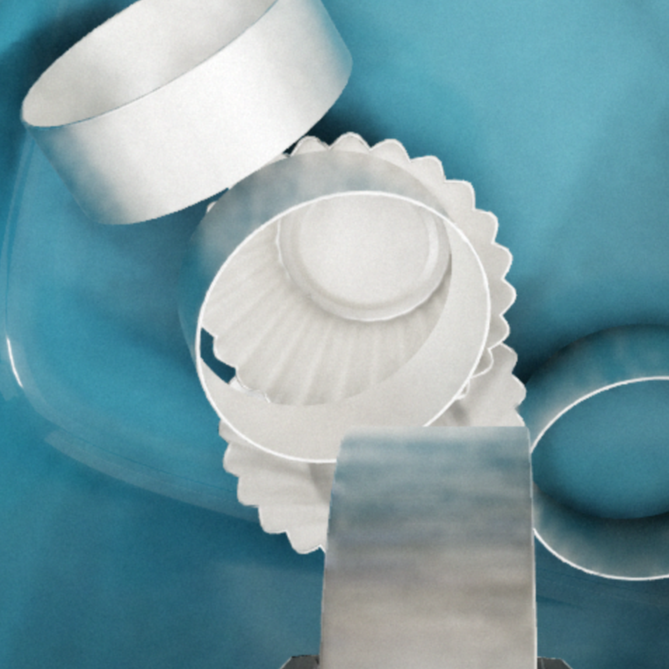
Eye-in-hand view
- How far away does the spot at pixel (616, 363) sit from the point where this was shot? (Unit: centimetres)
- approximately 26.2 centimetres
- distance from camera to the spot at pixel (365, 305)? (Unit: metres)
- approximately 0.265 metres
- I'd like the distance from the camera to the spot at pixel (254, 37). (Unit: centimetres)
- approximately 19.9 centimetres
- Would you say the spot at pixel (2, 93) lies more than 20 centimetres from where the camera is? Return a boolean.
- true
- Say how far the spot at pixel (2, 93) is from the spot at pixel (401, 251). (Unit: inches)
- approximately 2.9 inches
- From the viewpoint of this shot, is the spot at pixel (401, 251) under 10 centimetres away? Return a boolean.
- false
